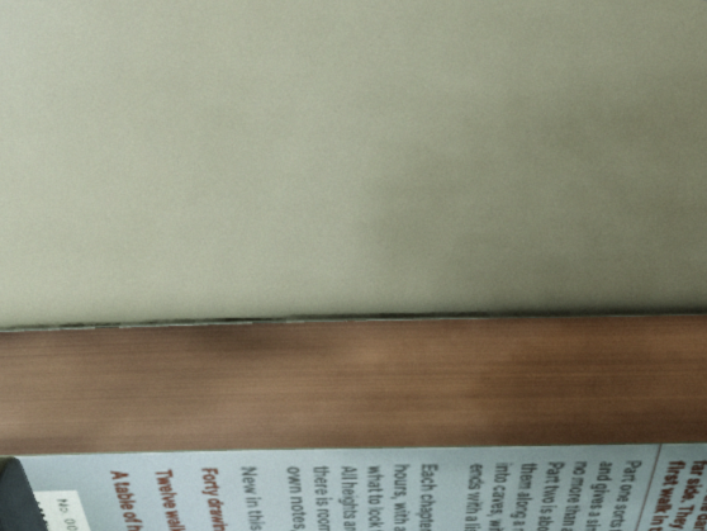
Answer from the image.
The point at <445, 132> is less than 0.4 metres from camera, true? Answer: yes
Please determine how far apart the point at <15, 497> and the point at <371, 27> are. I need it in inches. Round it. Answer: Roughly 3 inches in a straight line.
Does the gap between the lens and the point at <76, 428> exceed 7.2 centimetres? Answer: yes
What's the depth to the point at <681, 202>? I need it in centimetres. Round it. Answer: Approximately 15 centimetres.
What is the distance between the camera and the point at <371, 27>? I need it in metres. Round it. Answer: 0.13 metres.
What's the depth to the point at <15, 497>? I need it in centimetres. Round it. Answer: About 10 centimetres.
